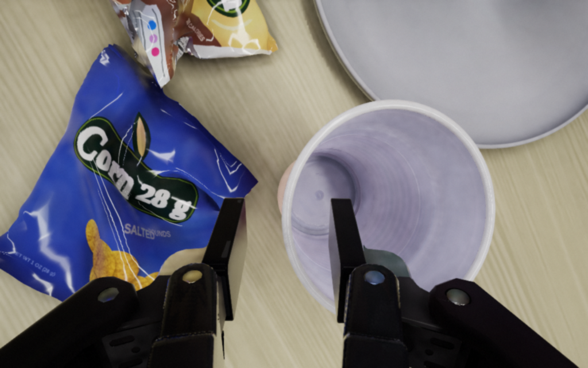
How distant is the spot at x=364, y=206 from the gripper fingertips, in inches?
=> 5.3
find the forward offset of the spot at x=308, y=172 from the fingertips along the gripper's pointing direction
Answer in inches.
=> 4.8
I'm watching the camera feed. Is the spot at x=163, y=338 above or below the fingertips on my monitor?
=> below
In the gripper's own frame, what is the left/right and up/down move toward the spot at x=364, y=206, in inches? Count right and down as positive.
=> 2.0, 2.4
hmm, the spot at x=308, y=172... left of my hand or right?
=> right
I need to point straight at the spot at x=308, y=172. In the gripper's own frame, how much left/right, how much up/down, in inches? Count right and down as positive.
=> 0.5, 1.6
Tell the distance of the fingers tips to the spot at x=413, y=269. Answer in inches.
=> 3.4
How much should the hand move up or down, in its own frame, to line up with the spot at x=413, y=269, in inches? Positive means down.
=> 1.9
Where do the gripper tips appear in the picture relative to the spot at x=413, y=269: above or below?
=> above
